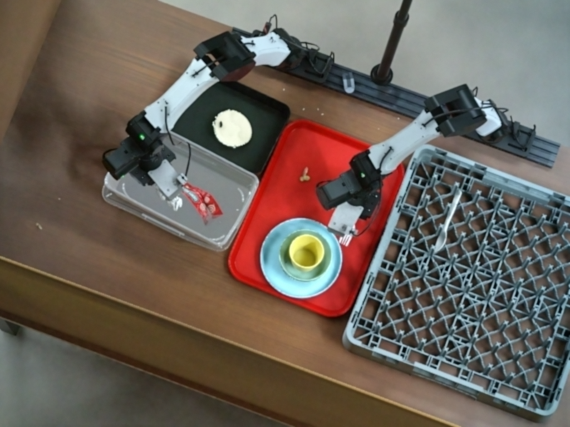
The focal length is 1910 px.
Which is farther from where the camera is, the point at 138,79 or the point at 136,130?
the point at 138,79

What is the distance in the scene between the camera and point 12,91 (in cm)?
435.1

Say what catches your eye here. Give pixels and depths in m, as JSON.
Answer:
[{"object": "white spoon", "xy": [440, 243], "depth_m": 4.347}, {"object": "grey dishwasher rack", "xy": [489, 178], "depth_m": 4.354}, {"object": "red snack wrapper", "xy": [204, 198], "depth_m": 4.371}, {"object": "white rice", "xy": [241, 130], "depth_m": 4.427}, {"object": "yellow cup", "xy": [304, 253], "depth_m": 4.336}]

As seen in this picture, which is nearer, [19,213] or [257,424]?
[19,213]

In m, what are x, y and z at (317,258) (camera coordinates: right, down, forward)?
(0.074, 0.103, 4.312)

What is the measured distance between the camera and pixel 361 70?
5.279 meters

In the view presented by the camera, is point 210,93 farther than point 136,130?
Yes

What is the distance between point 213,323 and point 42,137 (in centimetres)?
59.4

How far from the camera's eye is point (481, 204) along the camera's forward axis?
14.447ft

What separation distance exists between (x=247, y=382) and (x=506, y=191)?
841 millimetres

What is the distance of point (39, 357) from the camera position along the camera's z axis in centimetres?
507.6

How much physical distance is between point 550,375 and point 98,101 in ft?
4.003

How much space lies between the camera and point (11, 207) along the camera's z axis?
438.6cm

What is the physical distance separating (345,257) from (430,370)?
0.345m

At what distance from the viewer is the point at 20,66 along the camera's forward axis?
4.347 metres

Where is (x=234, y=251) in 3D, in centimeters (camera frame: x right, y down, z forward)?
(-11.5, 8.6, 435.2)

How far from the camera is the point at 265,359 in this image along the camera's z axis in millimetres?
3531

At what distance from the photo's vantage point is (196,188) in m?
4.380
